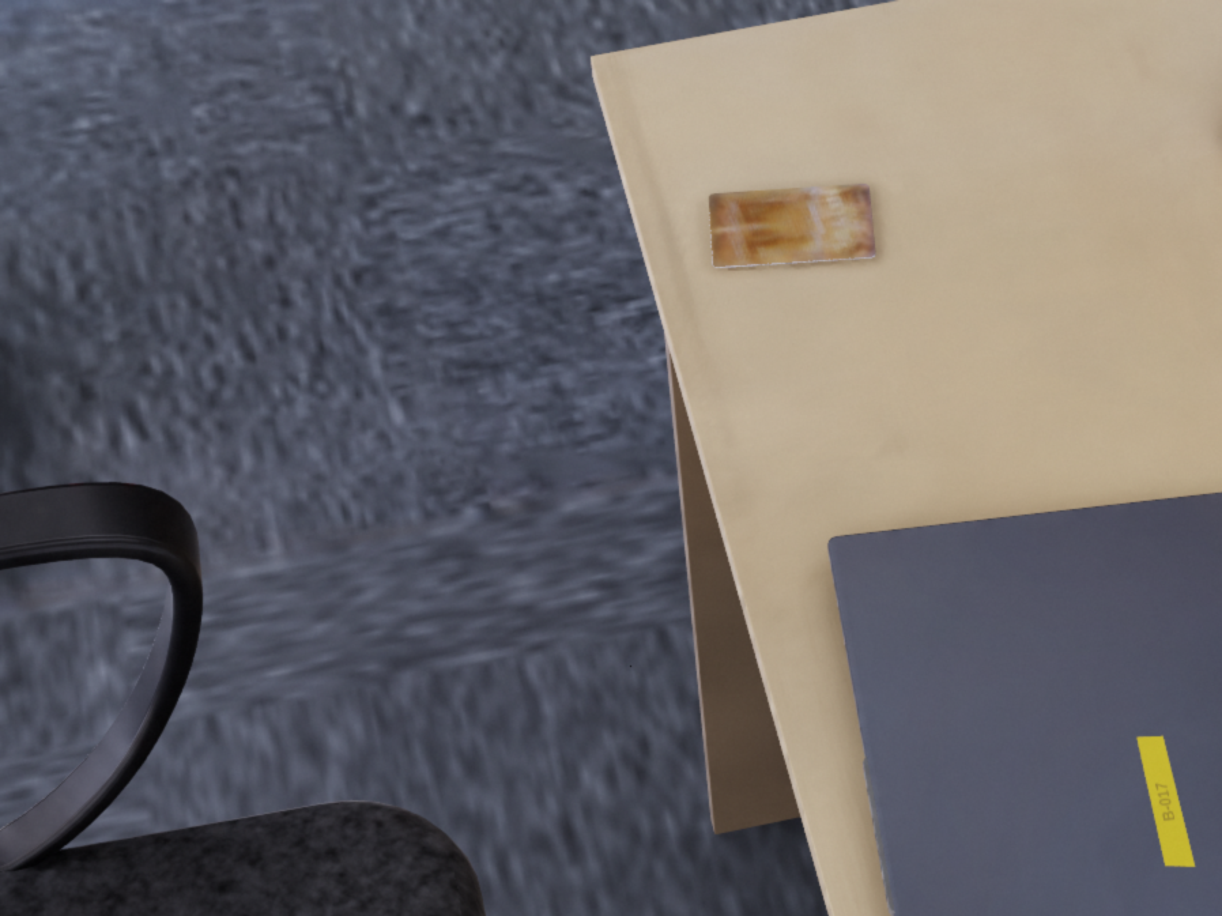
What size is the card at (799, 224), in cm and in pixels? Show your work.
Physical size ≈ 8.5 cm
Edge pixels: (710, 231), (871, 220)
Size in pixels = sqrt((871 - 710)^2 + (231 - 220)^2) = 161 px
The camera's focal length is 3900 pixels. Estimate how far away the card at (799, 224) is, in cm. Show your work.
Distance = focal length * physical size / size in pixels = 3900 * 8.5 / 161 = 205.9 cm
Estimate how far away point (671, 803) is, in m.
2.744
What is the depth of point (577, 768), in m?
2.765
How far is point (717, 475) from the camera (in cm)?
195.2
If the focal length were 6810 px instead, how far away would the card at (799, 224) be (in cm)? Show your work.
Distance = focal length * physical size / size in pixels = 6810 * 8.5 / 161 = 359.5 cm
